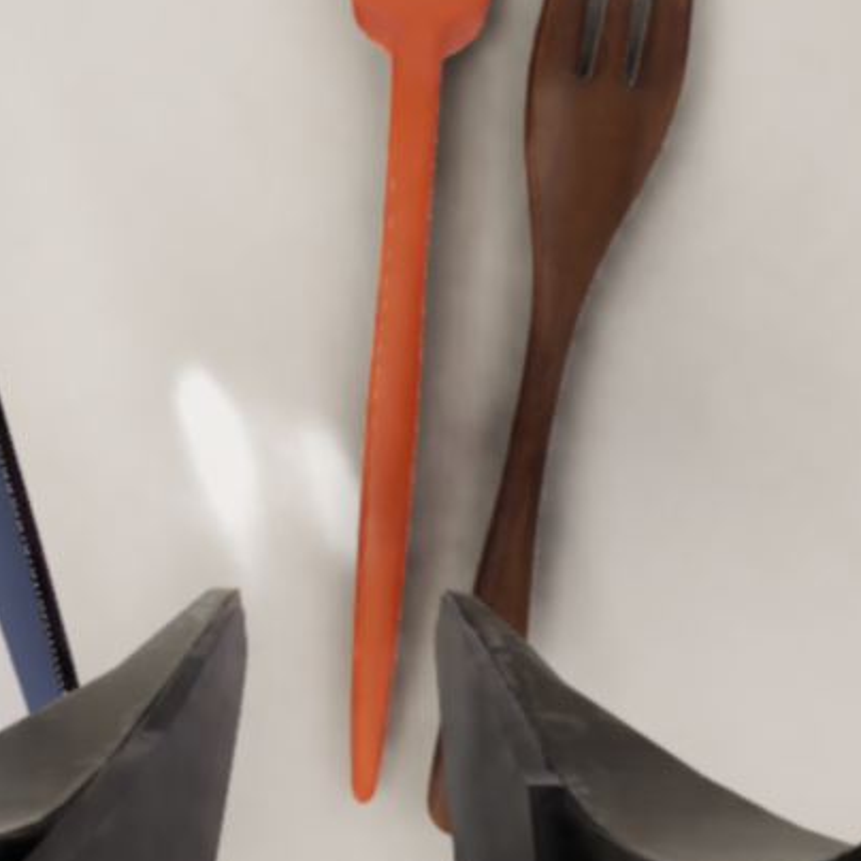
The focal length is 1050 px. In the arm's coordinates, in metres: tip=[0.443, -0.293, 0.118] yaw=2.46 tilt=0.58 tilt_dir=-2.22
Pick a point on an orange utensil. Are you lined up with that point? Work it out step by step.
Orange utensil: at (423, 11)
Where the gripper would land: (358, 490)
Gap right in the picture ≈ 0.008 m
Gap up in the picture ≈ 0.079 m
Picture right, in the arm's axes = (cos(yaw), sin(yaw)) = (cos(2.46), sin(2.46)) = (-0.777, 0.630)
Picture up, in the arm's axes = (-sin(yaw), cos(yaw)) = (-0.630, -0.777)
Move = gap right × picture right + gap up × picture up = 0.008 × (-0.777, 0.630) + 0.079 × (-0.630, -0.777) = (-0.056, -0.056) m
Target = tip + move = (0.443, -0.293) + (-0.056, -0.056) = (0.387, -0.349) m
Length of the move = √((-0.056)² + (-0.056)²) = 0.079 m
Lined up (within 0.02 m)? 0.079 ≥ 0.02, so no
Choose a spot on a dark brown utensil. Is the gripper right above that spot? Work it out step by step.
Dark brown utensil: at (572, 192)
Where the gripper would land: (358, 490)
Gap right in the picture ≈ 0.032 m
Gap up in the picture ≈ 0.052 m
Picture right, in the arm's axes = (cos(yaw), sin(yaw)) = (cos(2.46), sin(2.46)) = (-0.777, 0.630)
Picture up, in the arm's axes = (-sin(yaw), cos(yaw)) = (-0.630, -0.777)
Move = gap right × picture right + gap up × picture up = 0.032 × (-0.777, 0.630) + 0.052 × (-0.630, -0.777) = (-0.058, -0.020) m
Target = tip + move = (0.443, -0.293) + (-0.058, -0.020) = (0.385, -0.313) m
Length of the move = √((-0.058)² + (-0.020)²) = 0.061 m
Lined up (within 0.02 m)? 0.061 ≥ 0.02, so no
